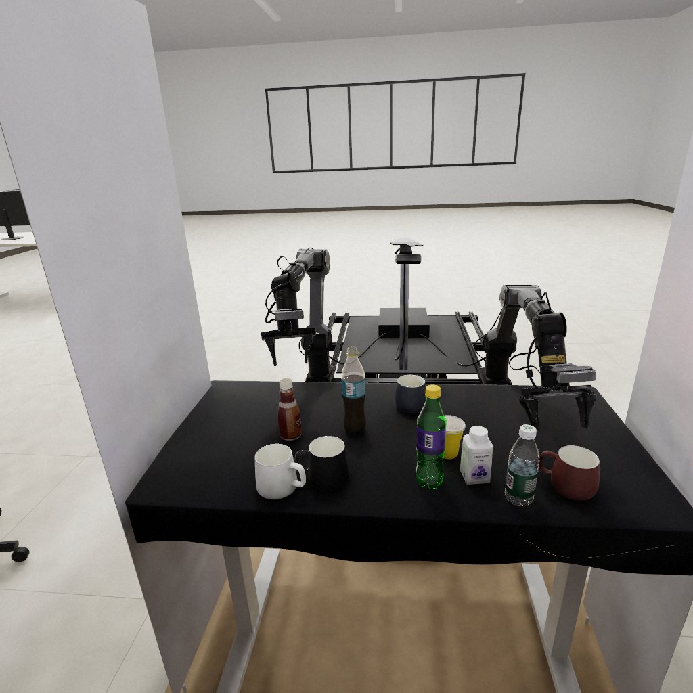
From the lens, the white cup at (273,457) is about 107.6 cm away.
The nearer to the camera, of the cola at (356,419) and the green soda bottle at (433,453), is the green soda bottle.
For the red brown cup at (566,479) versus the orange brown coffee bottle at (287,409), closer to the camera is the red brown cup.
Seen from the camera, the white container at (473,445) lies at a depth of 100.5 cm.
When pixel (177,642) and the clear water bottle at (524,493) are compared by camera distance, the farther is pixel (177,642).
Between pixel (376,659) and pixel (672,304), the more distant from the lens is pixel (376,659).
